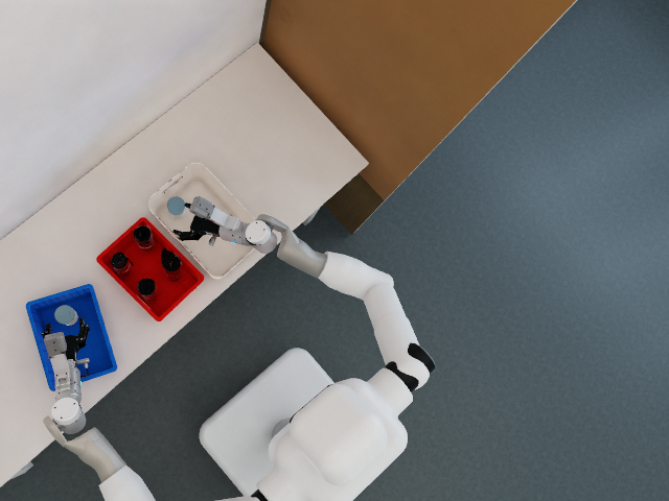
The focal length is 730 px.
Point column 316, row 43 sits 7 ft from the camera.
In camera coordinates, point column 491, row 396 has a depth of 10 ft.
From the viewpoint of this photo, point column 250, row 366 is 9 ft away.
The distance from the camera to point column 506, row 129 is 10 ft.
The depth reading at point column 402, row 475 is 9 ft.
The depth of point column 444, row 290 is 10 ft.
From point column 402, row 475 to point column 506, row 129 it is 5 ft.
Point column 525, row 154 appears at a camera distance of 10 ft.
